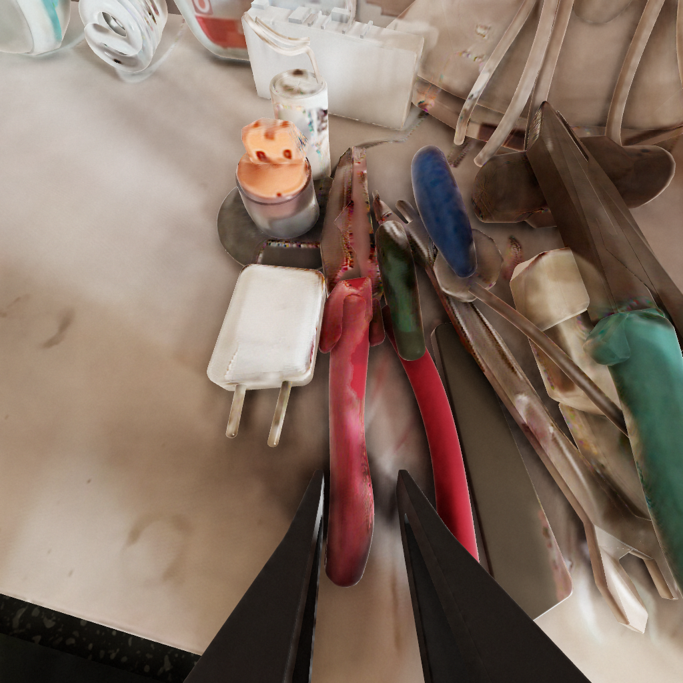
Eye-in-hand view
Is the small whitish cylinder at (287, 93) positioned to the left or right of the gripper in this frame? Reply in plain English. To bring the tool in line with the small whitish cylinder at (287, 93), nudge it left.
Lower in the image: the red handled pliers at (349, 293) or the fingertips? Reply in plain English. In the image, the fingertips appear lower than the red handled pliers at (349, 293).
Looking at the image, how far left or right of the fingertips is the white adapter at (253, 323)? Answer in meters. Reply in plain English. Compared with the fingertips, the white adapter at (253, 323) sits off to the side by 0.05 m to the left.
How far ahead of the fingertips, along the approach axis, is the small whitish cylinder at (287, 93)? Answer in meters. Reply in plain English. Only counting the approach direction, the small whitish cylinder at (287, 93) is forward of the fingertip plane by 0.10 m.
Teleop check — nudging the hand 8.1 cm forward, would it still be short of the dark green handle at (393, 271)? no
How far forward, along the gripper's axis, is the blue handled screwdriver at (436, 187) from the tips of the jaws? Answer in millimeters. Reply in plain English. The axial distance from the jaws to the blue handled screwdriver at (436, 187) is 92 mm.
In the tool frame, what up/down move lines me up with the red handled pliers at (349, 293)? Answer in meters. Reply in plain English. In gripper coordinates, the vertical correction needed to align with the red handled pliers at (349, 293) is 0.06 m up.
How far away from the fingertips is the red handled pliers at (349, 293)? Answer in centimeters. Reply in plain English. From the end effector fingertips to the red handled pliers at (349, 293) it is 8 cm.
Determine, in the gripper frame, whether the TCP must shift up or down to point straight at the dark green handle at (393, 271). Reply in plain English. For pointing at the dark green handle at (393, 271), the required vertical shift in gripper coordinates is up.
